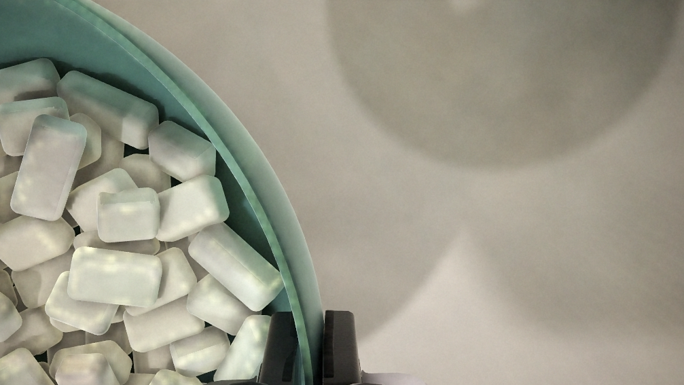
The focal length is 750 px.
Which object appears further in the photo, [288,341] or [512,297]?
[512,297]

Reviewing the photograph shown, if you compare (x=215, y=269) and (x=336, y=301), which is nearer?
(x=215, y=269)

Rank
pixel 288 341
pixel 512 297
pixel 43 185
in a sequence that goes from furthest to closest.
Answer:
1. pixel 512 297
2. pixel 43 185
3. pixel 288 341

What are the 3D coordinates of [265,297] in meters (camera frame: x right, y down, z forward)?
(-0.019, 0.027, 0.192)

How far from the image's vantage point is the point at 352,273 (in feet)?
0.815

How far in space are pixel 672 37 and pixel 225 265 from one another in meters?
0.140

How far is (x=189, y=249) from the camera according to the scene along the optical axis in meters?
0.197

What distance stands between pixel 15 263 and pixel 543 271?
153 millimetres

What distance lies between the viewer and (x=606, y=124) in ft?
0.727

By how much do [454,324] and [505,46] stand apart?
90mm

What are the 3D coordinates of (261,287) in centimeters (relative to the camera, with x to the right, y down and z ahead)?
(-2.1, 2.4, 19.2)

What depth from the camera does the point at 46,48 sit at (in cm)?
19.5

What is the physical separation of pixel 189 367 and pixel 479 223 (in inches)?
3.84

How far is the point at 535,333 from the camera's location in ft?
0.785

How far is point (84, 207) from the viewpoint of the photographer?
0.192 meters

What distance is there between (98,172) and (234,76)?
61 mm

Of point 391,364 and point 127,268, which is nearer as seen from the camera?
point 127,268

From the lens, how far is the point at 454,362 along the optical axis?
247 mm

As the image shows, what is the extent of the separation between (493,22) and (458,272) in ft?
0.257

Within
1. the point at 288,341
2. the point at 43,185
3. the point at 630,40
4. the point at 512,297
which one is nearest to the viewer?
the point at 288,341

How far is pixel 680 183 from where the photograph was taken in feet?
0.724

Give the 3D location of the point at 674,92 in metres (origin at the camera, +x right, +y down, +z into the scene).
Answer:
(0.095, -0.029, 0.216)

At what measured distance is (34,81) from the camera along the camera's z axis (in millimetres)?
191
